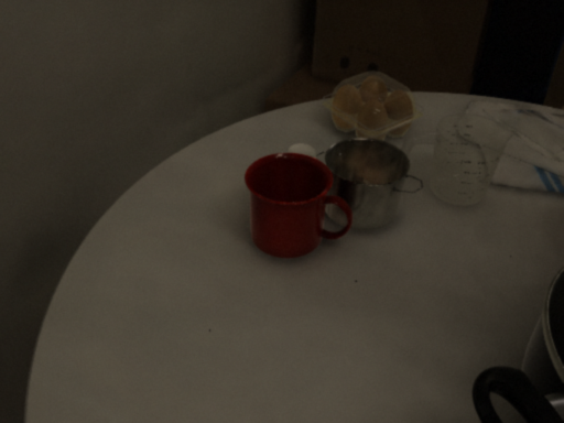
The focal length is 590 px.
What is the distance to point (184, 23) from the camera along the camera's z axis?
3.295 feet

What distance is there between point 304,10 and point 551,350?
3.814ft

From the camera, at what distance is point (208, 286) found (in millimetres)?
599

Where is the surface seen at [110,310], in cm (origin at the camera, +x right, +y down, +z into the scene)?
(-16.5, 9.5, 57.2)

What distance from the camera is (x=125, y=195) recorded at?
71.1 centimetres

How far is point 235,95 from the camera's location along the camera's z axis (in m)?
1.240

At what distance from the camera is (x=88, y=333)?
54.9 cm

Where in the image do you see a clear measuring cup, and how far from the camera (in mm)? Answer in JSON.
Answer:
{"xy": [472, 174], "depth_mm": 675}

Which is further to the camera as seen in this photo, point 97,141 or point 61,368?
point 97,141

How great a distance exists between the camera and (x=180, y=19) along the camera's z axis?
0.989 metres

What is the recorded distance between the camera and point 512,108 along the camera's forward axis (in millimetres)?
897

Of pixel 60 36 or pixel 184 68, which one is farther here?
pixel 184 68

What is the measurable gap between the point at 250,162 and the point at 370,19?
2.122ft

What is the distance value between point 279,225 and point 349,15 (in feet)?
2.696

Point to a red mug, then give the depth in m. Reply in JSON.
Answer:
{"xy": [286, 207], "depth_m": 0.586}

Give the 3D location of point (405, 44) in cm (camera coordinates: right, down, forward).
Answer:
(26.5, -35.7, 127.1)

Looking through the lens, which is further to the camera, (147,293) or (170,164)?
(170,164)

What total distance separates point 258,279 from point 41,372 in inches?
8.60

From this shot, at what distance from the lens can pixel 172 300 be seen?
0.584 metres
